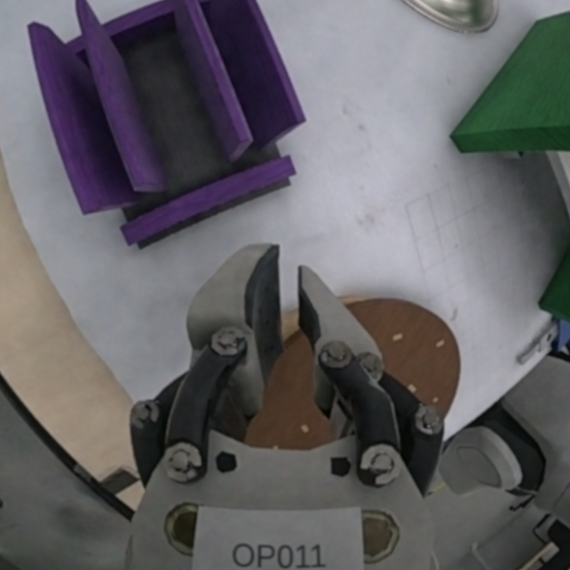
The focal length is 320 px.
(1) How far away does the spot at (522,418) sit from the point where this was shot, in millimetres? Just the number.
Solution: 360
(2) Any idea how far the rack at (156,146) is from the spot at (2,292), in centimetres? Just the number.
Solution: 14.6
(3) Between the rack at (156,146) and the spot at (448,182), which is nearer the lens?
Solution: rack at (156,146)
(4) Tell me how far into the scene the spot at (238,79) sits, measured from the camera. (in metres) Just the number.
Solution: 0.118
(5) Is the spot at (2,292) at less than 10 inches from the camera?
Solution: Yes
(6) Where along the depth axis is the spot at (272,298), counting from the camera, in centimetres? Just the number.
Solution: 10.8
